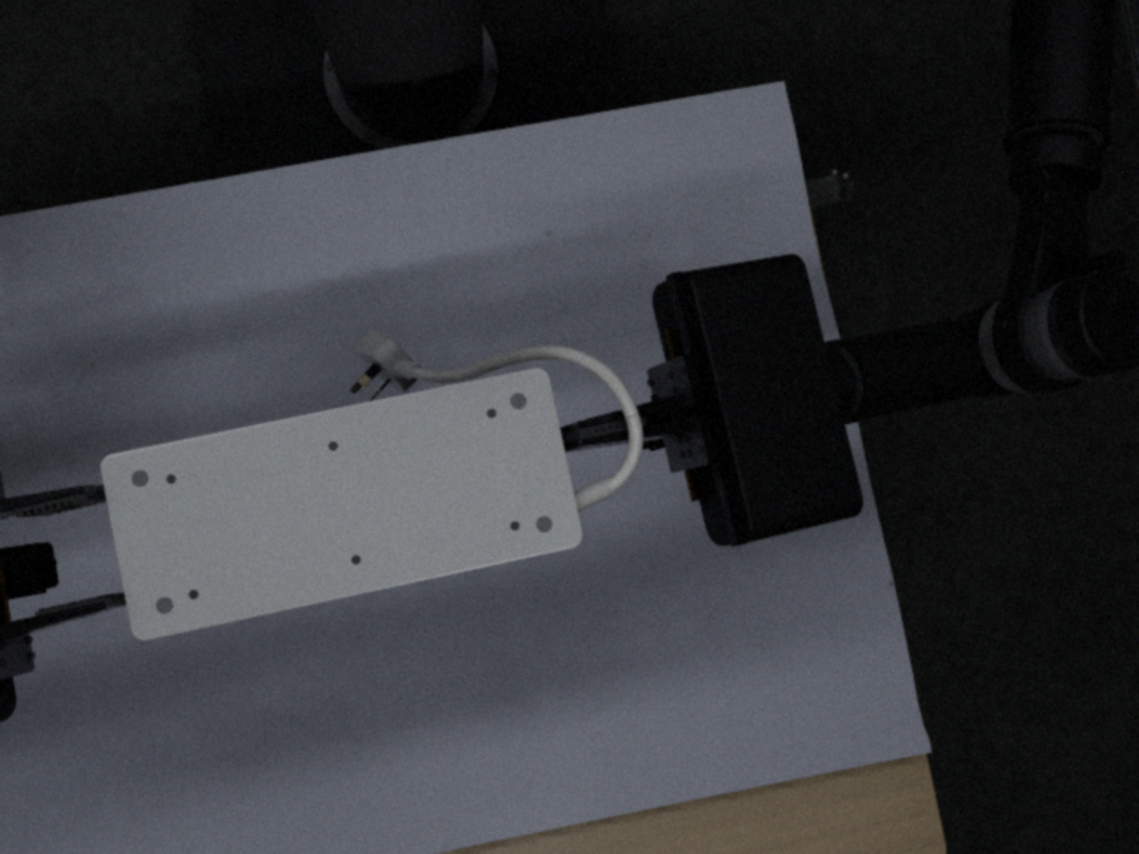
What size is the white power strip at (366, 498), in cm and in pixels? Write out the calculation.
True size ≈ 21.9 cm
Opposite edges: (115, 549), (566, 458)
Size in pixels = √((566 - 115)² + (549 - 458)²) = 460 px
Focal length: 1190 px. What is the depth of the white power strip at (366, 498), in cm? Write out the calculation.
Distance = focal length · true size / size in pixels = 1190 · 21.9 / 460 = 56.7 cm
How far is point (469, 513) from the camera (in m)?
0.575
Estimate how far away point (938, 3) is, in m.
1.566
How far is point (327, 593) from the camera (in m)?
0.568
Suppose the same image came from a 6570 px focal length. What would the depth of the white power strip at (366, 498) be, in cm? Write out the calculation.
Distance = focal length · true size / size in pixels = 6570 · 21.9 / 460 = 312.8 cm
